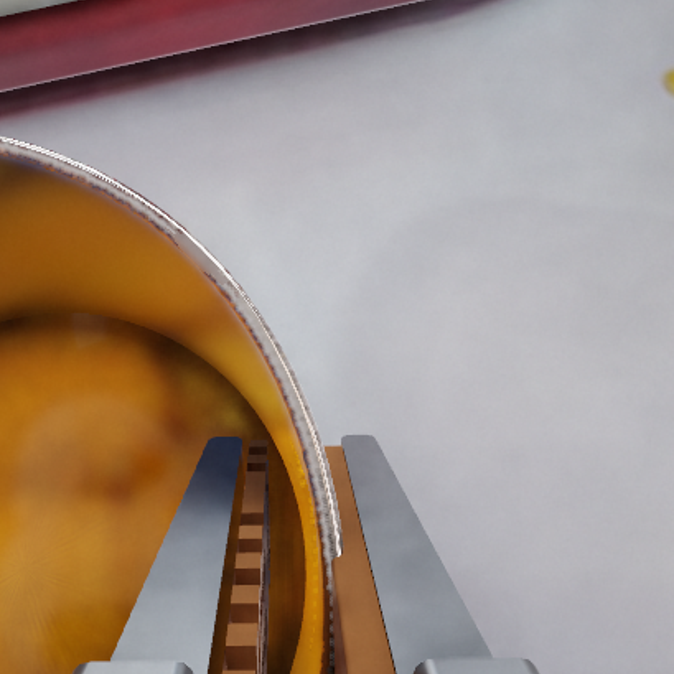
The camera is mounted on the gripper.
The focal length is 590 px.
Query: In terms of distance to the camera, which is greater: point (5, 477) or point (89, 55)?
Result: Point (89, 55)
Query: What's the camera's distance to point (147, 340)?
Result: About 10.2 cm
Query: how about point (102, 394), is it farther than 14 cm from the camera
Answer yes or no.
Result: No
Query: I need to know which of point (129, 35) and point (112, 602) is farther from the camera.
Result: Point (129, 35)
